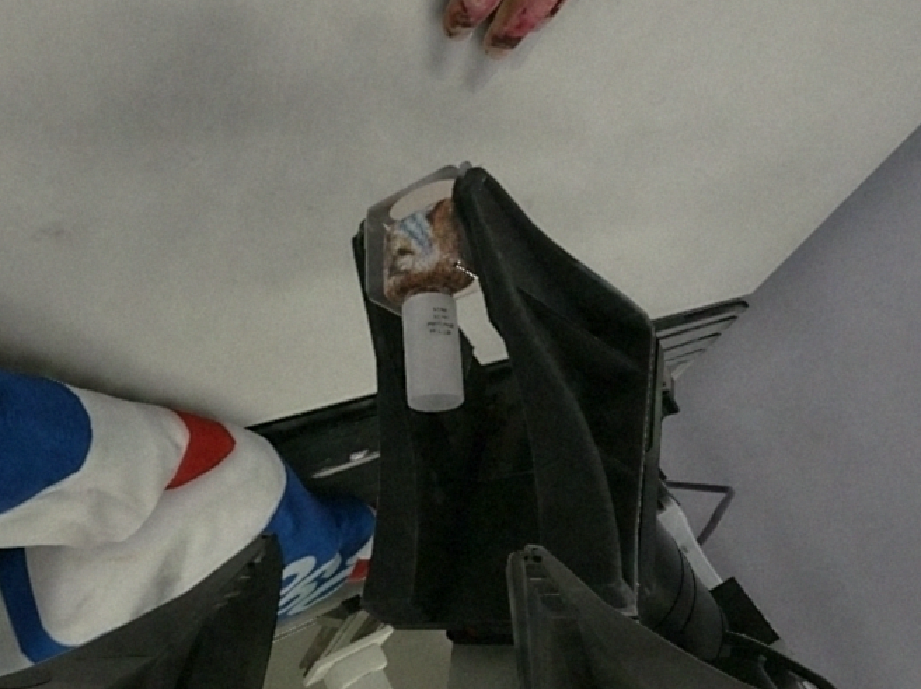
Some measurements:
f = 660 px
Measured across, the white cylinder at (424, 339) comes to 1.5 centimeters.
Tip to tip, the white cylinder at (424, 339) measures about 3.3 centimeters.
